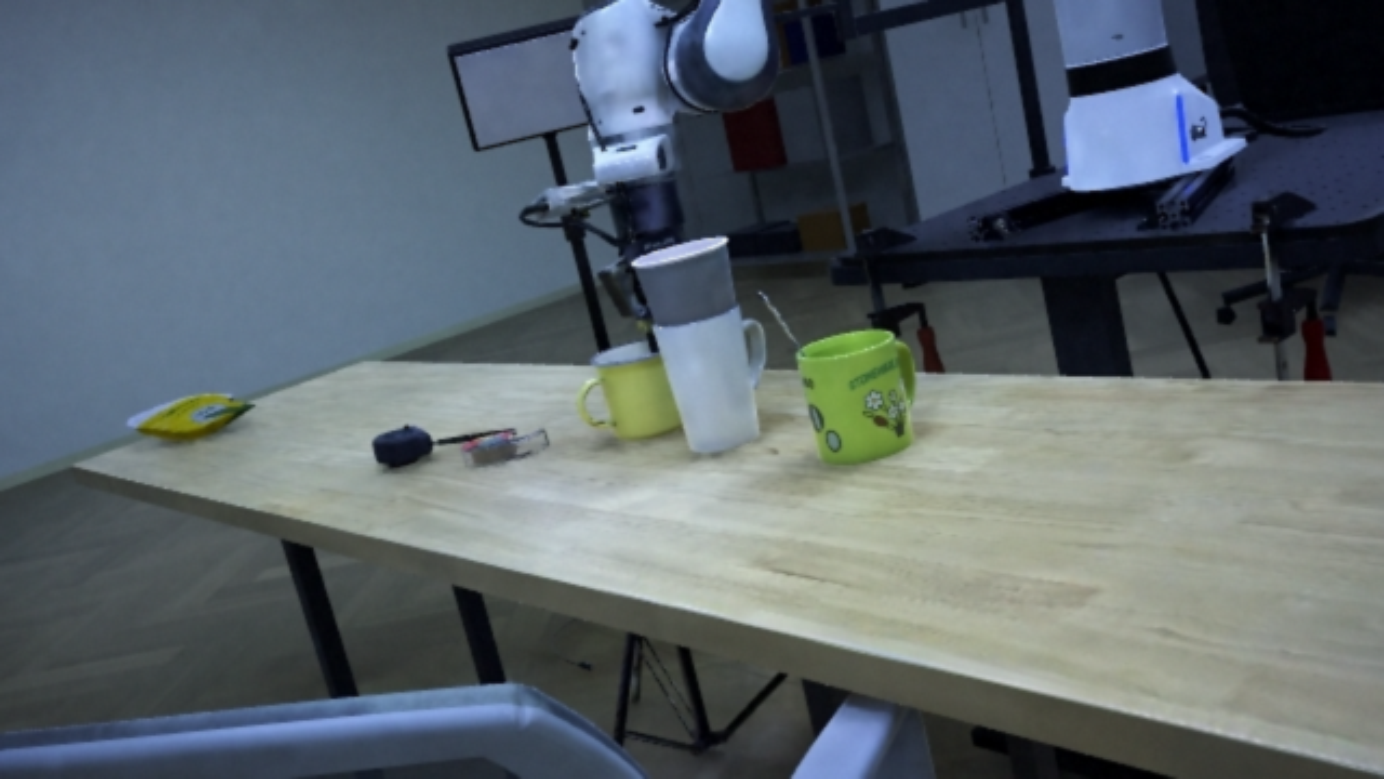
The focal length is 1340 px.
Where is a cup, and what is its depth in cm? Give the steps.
Pixel: (712, 410)
Edge pixels: (705, 320), (741, 446)
Size in pixels = sqrt((741 - 705)**2 + (446 - 320)**2) = 131 px
True size ~ 12.6 cm
Depth = focal length * true size / size in pixels = 1340 * 12.6 / 131 = 128.9 cm
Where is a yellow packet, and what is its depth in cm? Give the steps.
Pixel: (180, 414)
Edge pixels: (138, 431), (246, 404)
Size in pixels = sqrt((246 - 138)**2 + (431 - 404)**2) = 111 px
True size ~ 15.8 cm
Depth = focal length * true size / size in pixels = 1340 * 15.8 / 111 = 190.7 cm
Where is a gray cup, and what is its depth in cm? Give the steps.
Pixel: (688, 275)
Edge pixels: (644, 295), (730, 271)
Size in pixels = sqrt((730 - 644)**2 + (295 - 271)**2) = 89 px
True size ~ 8.2 cm
Depth = focal length * true size / size in pixels = 1340 * 8.2 / 89 = 123.5 cm
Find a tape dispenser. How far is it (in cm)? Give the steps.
Pixel: (509, 440)
Edge pixels: (462, 455), (547, 439)
Size in pixels = sqrt((547 - 462)**2 + (455 - 439)**2) = 86 px
True size ~ 9.0 cm
Depth = focal length * true size / size in pixels = 1340 * 9.0 / 86 = 140.2 cm
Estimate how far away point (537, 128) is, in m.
1.86
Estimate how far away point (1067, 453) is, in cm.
103.8
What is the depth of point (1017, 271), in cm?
150.3
